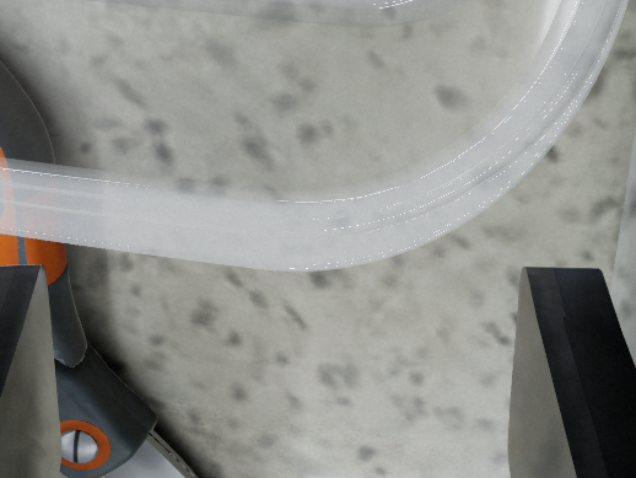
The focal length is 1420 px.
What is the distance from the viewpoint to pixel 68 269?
25.8 cm

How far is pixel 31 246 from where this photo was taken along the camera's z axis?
0.241 m

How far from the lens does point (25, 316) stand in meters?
0.116

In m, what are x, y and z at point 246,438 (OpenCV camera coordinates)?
(-0.014, 0.037, 0.266)

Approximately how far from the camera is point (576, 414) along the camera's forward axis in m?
0.105

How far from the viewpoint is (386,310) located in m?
0.245

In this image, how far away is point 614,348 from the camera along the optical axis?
0.371 ft

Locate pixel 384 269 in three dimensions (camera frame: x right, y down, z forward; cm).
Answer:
(1.1, 0.5, 24.1)

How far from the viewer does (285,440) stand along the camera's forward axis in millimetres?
264

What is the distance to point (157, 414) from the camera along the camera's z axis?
26.9 cm

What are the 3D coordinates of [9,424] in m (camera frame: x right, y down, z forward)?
(-0.024, 0.014, 0.107)

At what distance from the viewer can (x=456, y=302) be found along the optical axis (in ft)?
0.791
